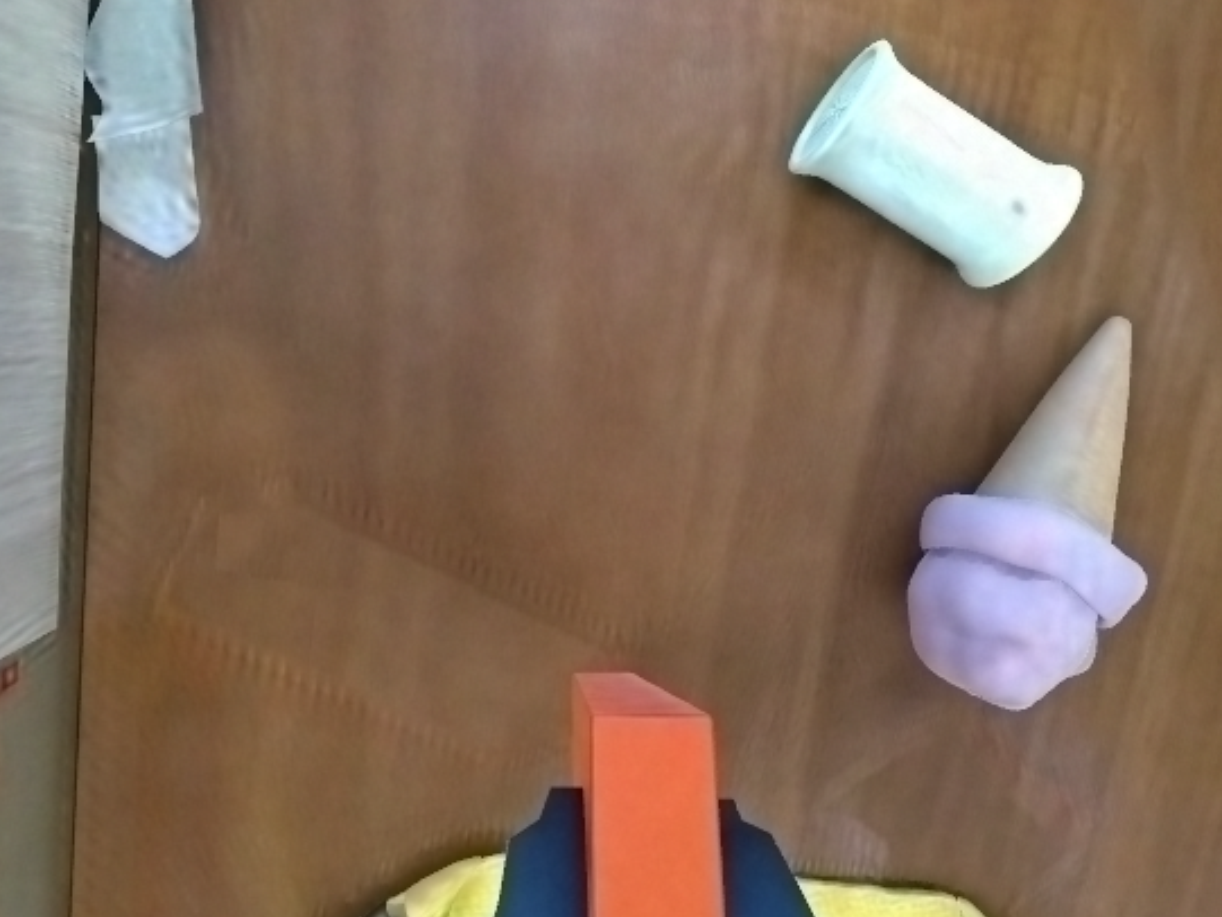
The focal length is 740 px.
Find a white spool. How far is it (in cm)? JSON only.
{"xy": [893, 129], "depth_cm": 14.4}
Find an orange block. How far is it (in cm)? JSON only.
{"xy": [662, 741], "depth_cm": 7.8}
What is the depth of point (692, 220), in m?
0.172
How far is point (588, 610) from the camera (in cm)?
18.6
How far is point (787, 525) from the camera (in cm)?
18.4
